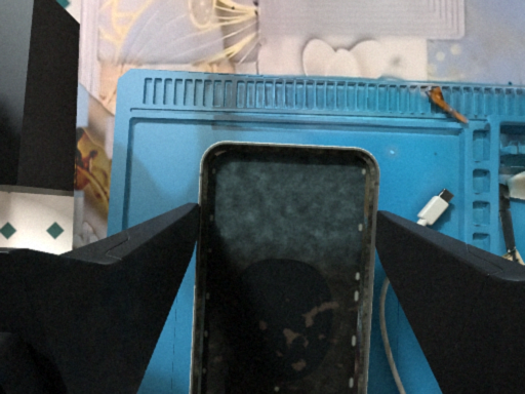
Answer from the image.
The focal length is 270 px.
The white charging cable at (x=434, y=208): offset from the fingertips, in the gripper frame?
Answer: 9.1 centimetres right / 1.7 centimetres down / 4.4 centimetres forward
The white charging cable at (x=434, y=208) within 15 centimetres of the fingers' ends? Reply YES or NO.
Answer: YES
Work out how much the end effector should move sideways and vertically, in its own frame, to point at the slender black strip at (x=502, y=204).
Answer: 13.5 centimetres right / 1.6 centimetres down
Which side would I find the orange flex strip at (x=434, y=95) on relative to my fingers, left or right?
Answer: Right
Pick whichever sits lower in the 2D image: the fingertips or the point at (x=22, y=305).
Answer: The point at (x=22, y=305)
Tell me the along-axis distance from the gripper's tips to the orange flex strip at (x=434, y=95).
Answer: 7.5 centimetres
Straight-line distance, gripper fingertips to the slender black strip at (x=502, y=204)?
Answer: 14.4 centimetres
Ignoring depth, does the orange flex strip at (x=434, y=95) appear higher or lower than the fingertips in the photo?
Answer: Higher
